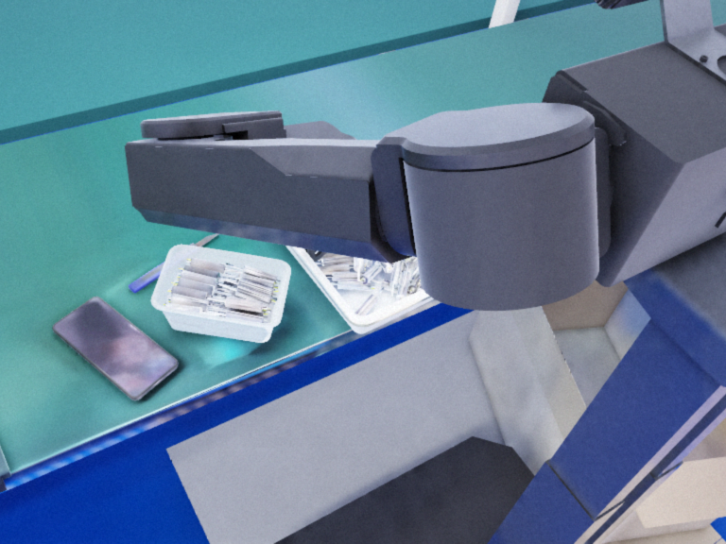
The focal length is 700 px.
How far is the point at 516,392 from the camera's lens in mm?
1704

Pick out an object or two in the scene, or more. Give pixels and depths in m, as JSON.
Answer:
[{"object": "translucent plastic box", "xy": [214, 280], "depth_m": 0.984}]

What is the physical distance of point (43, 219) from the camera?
1.100m

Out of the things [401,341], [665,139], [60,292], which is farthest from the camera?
[401,341]

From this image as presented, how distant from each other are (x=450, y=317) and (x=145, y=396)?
1.253m

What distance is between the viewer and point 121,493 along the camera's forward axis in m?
1.580

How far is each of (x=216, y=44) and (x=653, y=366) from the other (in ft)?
3.967

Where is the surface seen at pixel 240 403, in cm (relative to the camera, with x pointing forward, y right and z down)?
(177.1, -31.3, 33.7)

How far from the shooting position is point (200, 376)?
0.949 meters

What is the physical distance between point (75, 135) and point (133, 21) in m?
0.407

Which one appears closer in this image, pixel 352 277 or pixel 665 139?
pixel 665 139

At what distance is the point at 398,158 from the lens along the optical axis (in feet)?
1.495

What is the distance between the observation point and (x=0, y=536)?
4.867 feet

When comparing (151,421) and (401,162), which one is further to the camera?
(151,421)

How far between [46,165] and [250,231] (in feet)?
2.463

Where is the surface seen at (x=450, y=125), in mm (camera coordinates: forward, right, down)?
(461, 58, -97)

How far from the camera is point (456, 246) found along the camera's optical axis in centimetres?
42.7

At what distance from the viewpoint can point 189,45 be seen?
1476 millimetres
